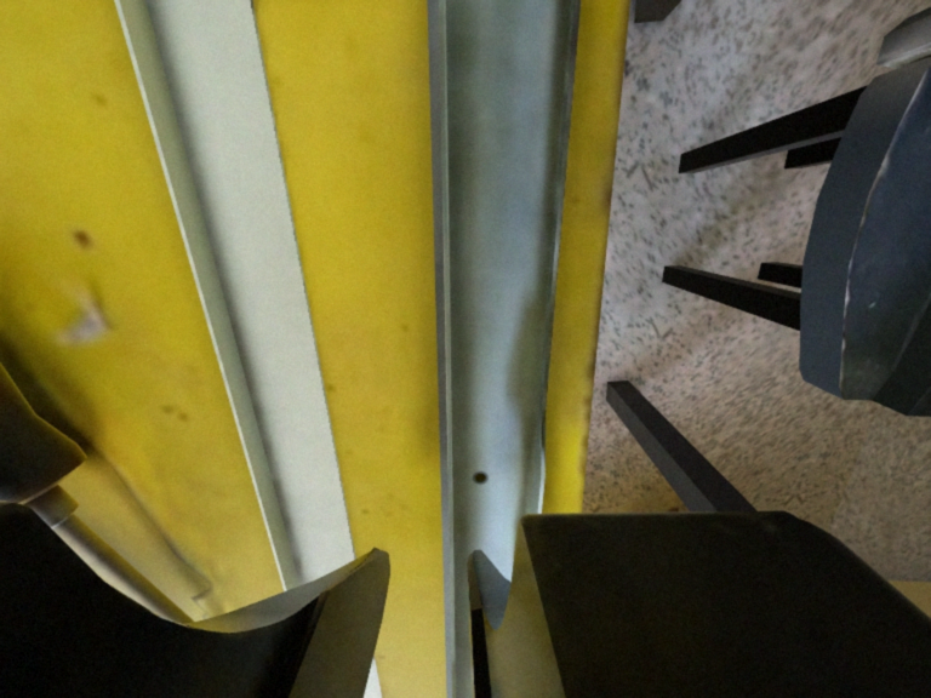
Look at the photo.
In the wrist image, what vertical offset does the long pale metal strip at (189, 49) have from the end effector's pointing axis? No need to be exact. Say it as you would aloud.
up by six inches
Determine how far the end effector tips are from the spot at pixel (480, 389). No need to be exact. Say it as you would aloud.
two inches
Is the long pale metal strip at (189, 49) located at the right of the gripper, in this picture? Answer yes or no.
no
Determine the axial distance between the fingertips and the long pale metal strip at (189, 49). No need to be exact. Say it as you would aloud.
one inch
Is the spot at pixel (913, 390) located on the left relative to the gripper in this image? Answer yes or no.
no
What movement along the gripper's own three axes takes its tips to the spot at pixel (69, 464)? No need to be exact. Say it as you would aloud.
left by five inches; up by one inch; forward by one inch
